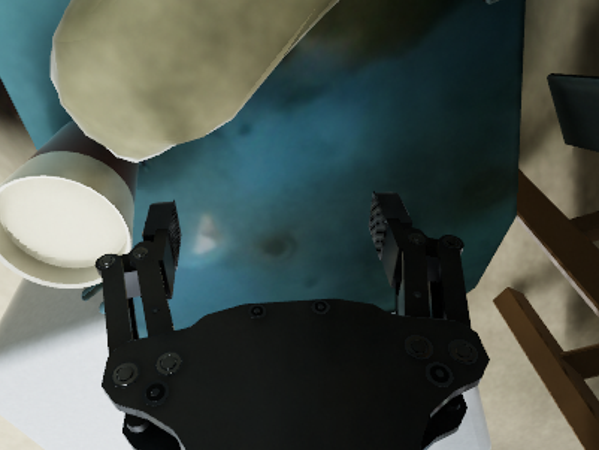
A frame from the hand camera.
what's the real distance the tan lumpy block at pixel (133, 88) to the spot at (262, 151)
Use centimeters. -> 11.4cm
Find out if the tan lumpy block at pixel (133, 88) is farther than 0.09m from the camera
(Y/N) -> Y
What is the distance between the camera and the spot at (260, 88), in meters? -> 0.247m
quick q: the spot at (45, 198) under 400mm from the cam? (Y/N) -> Y
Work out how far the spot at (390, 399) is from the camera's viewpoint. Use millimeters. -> 108mm
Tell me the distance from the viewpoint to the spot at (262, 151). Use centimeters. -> 26.9cm
